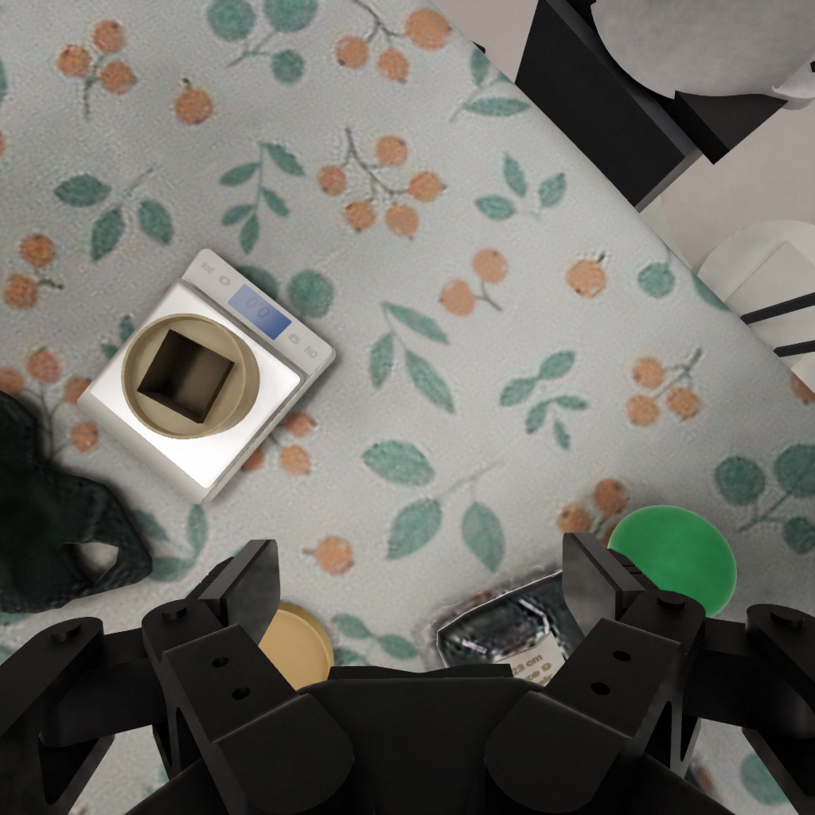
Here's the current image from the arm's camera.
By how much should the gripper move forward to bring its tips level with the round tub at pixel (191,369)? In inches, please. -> Around 5.2 inches to go.
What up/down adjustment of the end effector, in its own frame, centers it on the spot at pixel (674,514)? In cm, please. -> You'd move 2.1 centimeters down.
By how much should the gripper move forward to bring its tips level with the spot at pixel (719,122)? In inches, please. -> Around 6.4 inches to go.
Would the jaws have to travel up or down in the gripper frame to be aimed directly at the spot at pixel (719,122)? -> Move the gripper up.
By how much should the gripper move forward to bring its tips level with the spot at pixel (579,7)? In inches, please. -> Around 7.3 inches to go.
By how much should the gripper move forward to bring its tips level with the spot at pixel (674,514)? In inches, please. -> Around 4.0 inches to go.
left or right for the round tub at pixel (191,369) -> Left, no doubt.
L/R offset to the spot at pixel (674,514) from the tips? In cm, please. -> Estimate: 13.5 centimeters to the right.
